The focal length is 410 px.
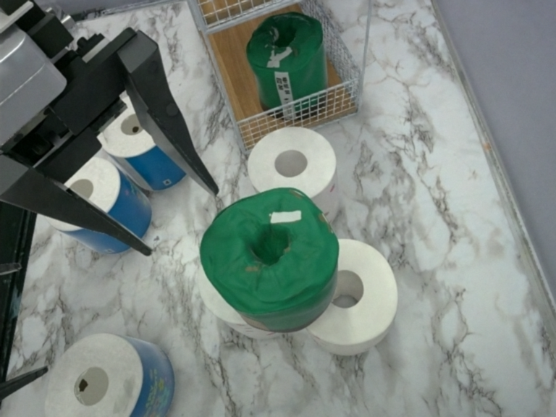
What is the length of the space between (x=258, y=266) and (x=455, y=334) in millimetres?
307

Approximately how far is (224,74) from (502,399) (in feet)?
2.038

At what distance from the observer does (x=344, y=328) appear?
417 millimetres

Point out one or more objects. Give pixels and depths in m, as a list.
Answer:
- wire shelf (228,38): 0.756 m
- green paper roll (263,274): 0.324 m

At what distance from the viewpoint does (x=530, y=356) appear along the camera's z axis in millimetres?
480

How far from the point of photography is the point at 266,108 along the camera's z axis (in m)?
0.654

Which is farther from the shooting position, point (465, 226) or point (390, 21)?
point (390, 21)

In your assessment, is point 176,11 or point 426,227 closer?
point 426,227

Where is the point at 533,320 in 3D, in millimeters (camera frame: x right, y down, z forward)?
(308, 134, 496)

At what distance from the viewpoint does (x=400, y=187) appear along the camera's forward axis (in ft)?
1.952

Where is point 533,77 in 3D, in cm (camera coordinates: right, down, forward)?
(29.7, -15.2, 48.0)

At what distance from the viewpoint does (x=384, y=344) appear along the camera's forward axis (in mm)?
510

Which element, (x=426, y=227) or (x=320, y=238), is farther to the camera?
(x=426, y=227)

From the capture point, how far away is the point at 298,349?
1.719 feet

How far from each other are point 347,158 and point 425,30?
287 millimetres

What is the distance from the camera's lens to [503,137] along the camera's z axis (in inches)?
22.60

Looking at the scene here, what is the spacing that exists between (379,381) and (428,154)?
32.5 cm

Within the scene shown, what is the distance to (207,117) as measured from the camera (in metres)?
0.704
